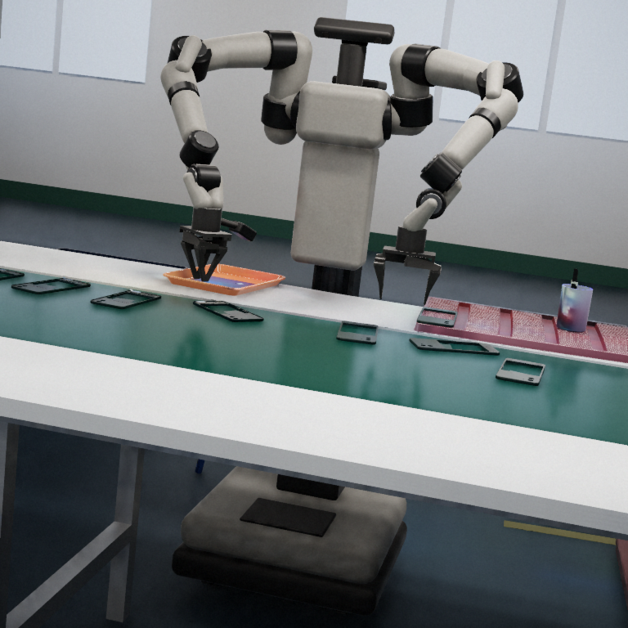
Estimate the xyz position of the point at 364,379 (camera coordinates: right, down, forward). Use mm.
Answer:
(81, 107, 1807)

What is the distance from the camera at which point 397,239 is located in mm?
2175

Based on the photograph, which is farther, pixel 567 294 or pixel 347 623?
pixel 347 623

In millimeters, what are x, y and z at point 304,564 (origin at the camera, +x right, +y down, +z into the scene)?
(-21, 567, 2528)

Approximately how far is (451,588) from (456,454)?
1481 millimetres

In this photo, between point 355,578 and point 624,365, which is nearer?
point 624,365

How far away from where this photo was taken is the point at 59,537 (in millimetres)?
2864

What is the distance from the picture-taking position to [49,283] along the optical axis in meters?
2.286

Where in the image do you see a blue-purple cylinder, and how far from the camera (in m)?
[570, 304], 2.308 m

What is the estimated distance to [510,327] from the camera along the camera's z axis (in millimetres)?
2335

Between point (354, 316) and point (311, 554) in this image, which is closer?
point (354, 316)

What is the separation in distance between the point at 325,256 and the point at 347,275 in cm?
13.2

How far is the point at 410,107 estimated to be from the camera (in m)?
2.465

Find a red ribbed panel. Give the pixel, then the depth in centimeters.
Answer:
(505, 319), 242.1 centimeters

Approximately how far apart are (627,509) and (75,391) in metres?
0.743

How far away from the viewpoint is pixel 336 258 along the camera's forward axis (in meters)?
2.561

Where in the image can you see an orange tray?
(223, 271)

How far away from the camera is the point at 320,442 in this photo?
144.0 cm

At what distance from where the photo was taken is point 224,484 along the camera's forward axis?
280.9 centimetres

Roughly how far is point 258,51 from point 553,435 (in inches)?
48.47
